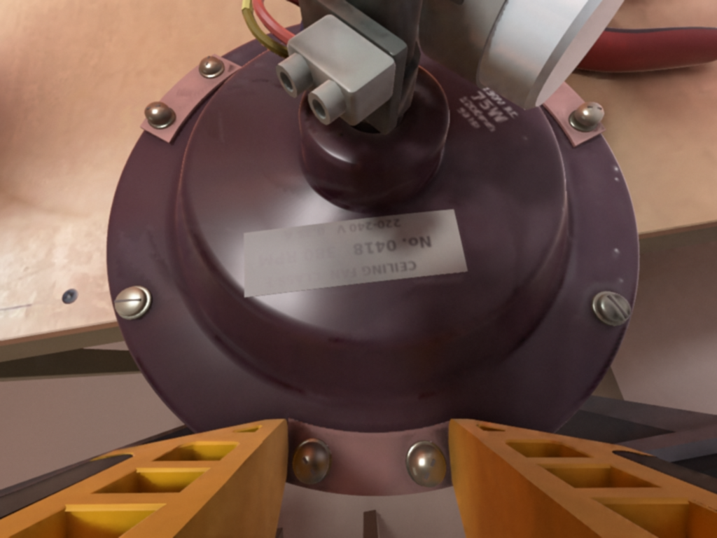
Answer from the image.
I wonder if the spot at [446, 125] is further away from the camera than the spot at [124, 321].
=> no
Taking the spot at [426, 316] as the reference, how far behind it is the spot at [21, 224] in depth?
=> around 0.089 meters
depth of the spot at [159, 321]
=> around 0.090 meters
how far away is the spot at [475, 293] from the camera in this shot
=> around 0.073 meters
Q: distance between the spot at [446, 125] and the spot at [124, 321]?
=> around 0.108 meters
